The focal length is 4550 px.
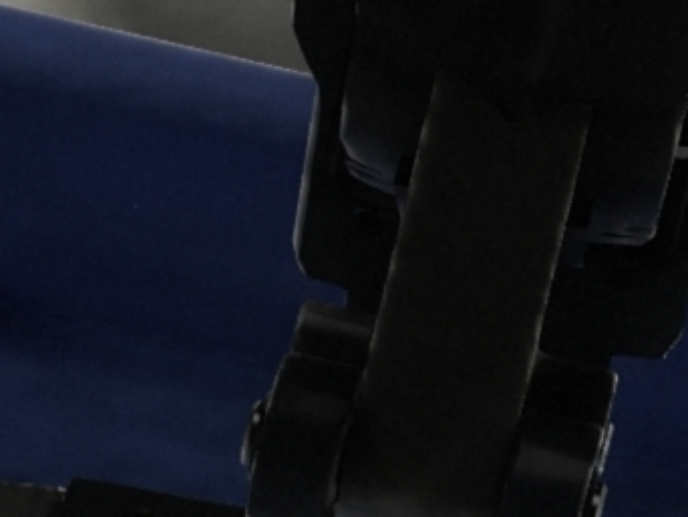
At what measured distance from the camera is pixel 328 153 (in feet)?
1.212

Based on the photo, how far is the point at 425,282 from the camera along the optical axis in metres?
0.332

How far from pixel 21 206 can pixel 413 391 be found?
0.241m

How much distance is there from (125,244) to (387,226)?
0.194 metres

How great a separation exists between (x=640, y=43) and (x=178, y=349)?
0.822 ft

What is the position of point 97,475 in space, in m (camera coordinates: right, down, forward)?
(-0.031, 0.027, 0.568)

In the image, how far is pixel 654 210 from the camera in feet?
1.129

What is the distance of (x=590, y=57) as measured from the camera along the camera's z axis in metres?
0.331

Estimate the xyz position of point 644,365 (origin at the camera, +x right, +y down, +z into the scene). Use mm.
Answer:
(36, 13, 551)

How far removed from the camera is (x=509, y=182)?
0.333m

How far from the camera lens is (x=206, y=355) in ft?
1.886

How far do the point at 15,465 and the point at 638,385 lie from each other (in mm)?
79

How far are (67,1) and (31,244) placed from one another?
6.5cm

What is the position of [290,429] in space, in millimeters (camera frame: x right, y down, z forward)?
(-4, 12, 330)

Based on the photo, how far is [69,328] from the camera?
0.579 m

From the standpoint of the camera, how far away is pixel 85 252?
570mm

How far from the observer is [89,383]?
57.8 cm
